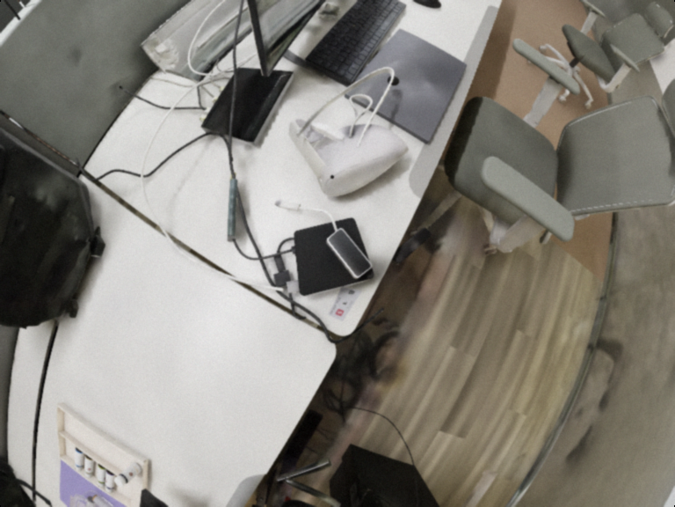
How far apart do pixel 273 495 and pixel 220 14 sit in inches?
60.61

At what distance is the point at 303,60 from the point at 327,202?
37.6cm

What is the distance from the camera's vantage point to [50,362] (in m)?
0.43

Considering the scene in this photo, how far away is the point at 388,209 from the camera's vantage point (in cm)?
54.0

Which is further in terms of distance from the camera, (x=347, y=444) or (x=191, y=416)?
(x=347, y=444)

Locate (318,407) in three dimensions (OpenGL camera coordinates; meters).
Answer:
(-0.082, -0.662, -1.132)

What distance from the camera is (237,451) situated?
17.46 inches

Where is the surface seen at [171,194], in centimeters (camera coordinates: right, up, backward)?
(-34.1, 12.0, -52.2)

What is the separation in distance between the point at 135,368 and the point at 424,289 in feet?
3.68

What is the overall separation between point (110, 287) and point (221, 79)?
0.54 metres

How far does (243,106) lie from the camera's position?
1.735 feet

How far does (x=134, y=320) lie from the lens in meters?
0.47

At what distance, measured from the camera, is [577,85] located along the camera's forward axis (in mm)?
709

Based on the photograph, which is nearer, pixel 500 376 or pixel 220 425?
pixel 220 425

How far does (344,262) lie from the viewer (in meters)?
0.44

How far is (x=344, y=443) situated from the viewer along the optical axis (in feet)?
3.63

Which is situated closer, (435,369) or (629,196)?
(629,196)

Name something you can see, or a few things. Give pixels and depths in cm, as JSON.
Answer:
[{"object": "hub", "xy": [348, 250], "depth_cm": 44.6}, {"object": "headset", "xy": [330, 161], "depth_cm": 47.3}, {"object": "monitor", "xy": [277, 31], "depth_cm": 42.0}, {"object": "black box", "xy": [317, 260], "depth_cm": 46.1}]
